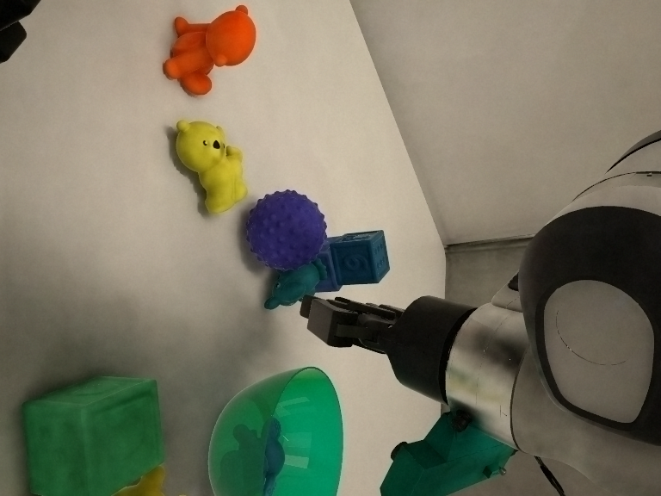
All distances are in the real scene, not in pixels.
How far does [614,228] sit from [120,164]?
0.326 meters

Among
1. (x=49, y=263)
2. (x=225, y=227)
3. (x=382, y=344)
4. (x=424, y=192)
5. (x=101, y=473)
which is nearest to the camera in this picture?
(x=101, y=473)

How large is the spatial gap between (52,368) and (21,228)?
0.293ft

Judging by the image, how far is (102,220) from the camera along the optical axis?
0.333m

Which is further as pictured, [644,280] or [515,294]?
[515,294]

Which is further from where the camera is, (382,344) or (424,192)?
(424,192)

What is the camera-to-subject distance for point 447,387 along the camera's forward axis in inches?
11.73

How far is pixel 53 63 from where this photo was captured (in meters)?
0.310

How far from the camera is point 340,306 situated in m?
0.400

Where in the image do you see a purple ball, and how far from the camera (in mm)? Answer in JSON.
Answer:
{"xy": [280, 239], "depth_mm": 447}

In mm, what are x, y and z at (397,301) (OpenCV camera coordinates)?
(141, 113, 972)

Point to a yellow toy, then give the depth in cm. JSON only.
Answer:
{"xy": [192, 140], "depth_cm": 38.8}

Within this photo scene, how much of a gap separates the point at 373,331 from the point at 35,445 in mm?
228

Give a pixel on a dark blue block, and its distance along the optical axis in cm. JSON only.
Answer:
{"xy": [370, 263], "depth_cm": 54.1}

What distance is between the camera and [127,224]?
353 mm

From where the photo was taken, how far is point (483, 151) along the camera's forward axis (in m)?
1.126

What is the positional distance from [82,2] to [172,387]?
300mm

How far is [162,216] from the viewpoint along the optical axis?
0.386m

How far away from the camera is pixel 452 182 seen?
1238 millimetres

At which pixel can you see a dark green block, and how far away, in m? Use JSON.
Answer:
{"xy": [70, 448], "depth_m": 0.254}

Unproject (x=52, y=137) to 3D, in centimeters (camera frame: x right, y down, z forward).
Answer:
(-18.3, -7.3, 30.4)
